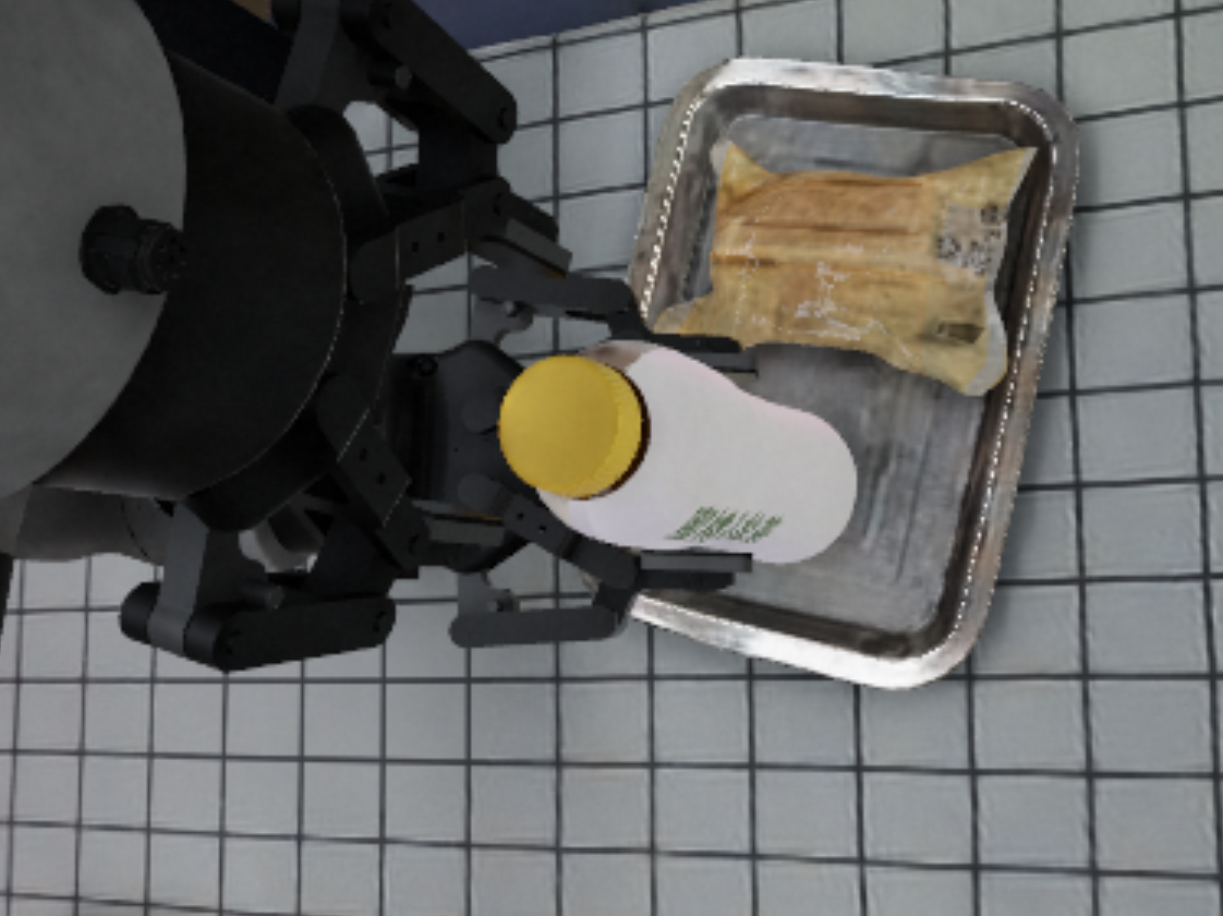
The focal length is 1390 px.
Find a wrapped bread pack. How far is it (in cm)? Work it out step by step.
Position in the image: (887, 273)
Endpoints: (713, 232), (997, 271)
Apparent size = sqrt((997 - 713)^2 + (271 - 232)^2) = 287 px
True size: about 12.1 cm
Distance from the camera = focal length * true size / apparent size = 1390 * 12.1 / 287 = 58.6 cm
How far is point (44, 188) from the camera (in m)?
0.169
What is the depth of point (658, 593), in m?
0.617
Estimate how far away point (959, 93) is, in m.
0.583
